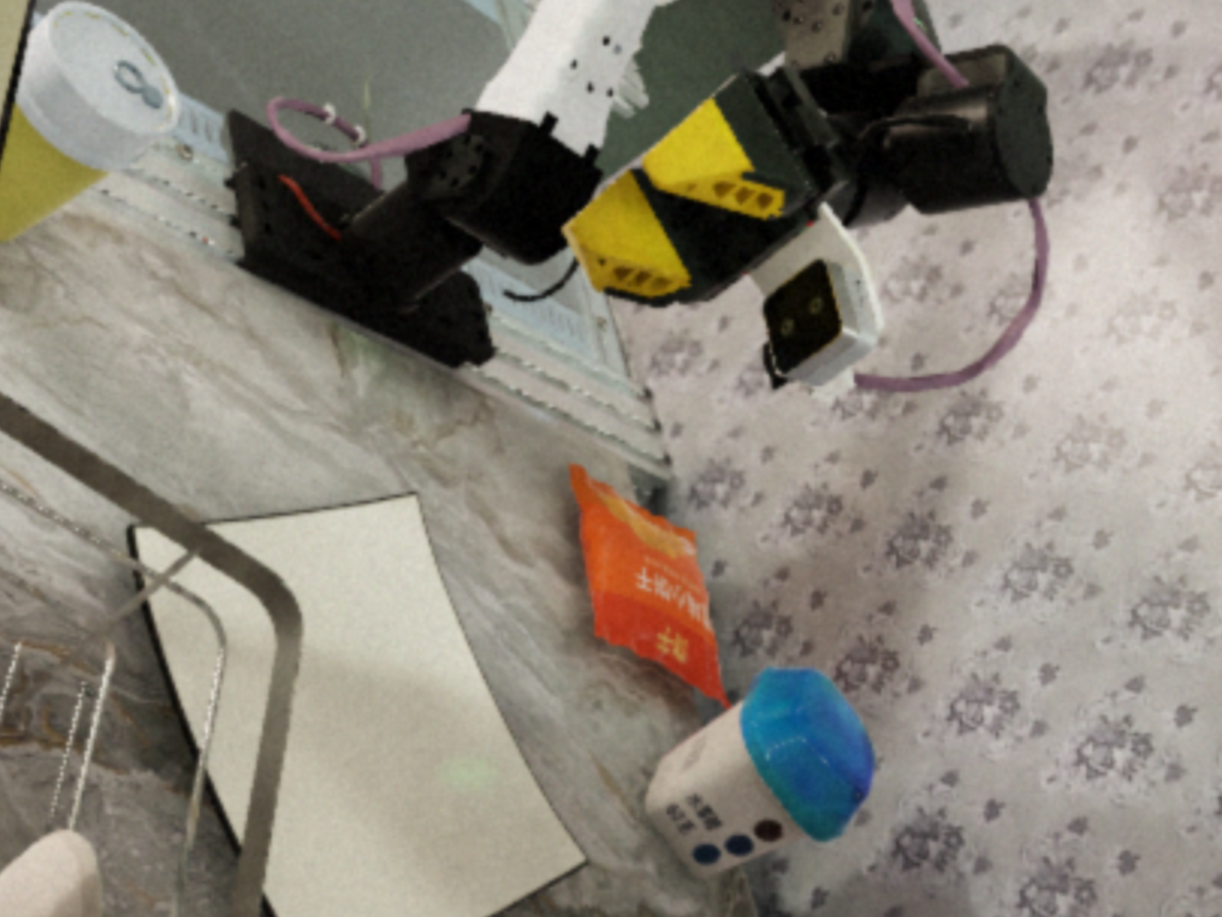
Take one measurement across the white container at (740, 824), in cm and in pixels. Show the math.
Real span ≈ 7.7 cm
Opposite edges: (685, 739), (744, 862)
Span in the image = √((744 − 685)² + (862 − 739)²) = 136 px
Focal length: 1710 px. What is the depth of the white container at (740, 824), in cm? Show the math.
Distance = focal length × real span / span in the image = 1710 × 7.7 / 136 = 96.8 cm
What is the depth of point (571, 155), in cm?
97.7
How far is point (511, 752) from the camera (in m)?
0.871
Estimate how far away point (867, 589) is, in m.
1.117
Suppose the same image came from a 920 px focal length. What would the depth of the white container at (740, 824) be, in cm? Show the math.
Distance = focal length × real span / span in the image = 920 × 7.7 / 136 = 52.1 cm
